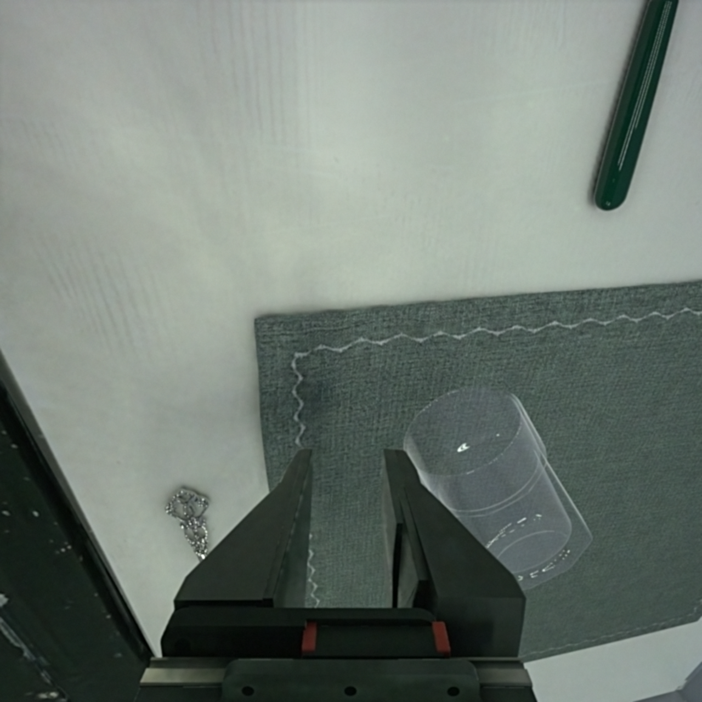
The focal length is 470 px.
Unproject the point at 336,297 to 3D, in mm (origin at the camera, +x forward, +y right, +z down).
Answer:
(240, -7, -27)

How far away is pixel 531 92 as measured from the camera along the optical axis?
203mm

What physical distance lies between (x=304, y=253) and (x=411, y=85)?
83 millimetres

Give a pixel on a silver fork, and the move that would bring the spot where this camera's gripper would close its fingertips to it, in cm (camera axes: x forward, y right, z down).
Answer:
(203, 541), offset (13.5, -10.0, 7.9)

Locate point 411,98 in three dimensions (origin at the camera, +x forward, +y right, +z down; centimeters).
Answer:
(19.5, 2.5, -10.4)

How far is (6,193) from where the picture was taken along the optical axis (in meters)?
0.19

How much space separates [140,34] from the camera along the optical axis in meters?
0.17

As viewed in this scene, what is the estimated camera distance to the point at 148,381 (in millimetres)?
246

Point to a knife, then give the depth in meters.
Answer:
(624, 158), 0.215 meters

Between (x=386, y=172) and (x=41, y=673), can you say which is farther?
(x=41, y=673)

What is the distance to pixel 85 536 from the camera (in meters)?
0.33

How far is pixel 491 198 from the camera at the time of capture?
0.744ft

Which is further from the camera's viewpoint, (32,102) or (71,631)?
(71,631)

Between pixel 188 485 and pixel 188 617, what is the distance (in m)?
0.20

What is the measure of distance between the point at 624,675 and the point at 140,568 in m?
0.70

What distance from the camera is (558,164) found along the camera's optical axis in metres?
0.22

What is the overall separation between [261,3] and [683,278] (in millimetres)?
265

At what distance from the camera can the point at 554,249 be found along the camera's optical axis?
0.25 m

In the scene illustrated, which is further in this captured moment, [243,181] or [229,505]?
[229,505]
